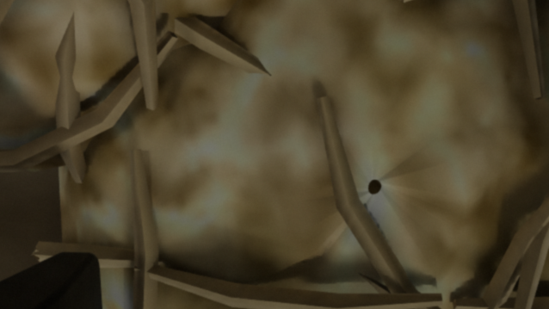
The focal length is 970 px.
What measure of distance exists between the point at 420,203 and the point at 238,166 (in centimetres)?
2.1

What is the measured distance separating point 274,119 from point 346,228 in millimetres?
15

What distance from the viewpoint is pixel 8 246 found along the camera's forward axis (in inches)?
6.97

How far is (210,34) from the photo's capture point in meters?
0.112

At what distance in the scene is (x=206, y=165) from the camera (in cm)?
11.3

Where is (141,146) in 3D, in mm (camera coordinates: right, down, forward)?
(-16, -1, 116)

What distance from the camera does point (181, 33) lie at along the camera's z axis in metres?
0.113

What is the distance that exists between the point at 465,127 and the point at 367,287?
0.022 meters

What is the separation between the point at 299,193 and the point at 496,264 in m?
0.025

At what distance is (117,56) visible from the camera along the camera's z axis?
111mm

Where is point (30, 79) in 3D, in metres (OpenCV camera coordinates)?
(-0.027, -0.008, 0.111)

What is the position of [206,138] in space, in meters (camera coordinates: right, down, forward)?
(-0.008, -0.002, 0.113)

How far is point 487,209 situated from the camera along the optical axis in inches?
4.40

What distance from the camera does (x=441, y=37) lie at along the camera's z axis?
0.112 metres

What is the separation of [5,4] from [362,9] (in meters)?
0.039

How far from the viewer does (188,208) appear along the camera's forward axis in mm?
114

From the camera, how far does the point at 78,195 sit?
12.2 centimetres

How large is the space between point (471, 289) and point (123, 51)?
0.160 ft
